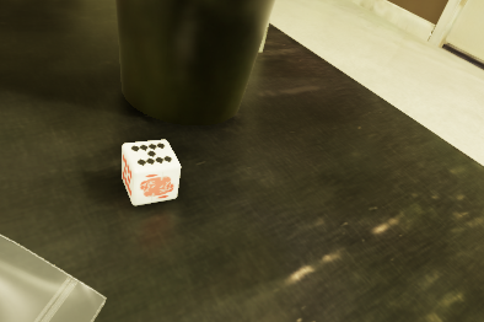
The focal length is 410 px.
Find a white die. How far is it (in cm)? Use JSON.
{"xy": [140, 170], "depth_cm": 13.0}
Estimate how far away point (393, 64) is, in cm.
150.6
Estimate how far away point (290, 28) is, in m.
1.519
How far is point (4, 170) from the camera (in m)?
0.139
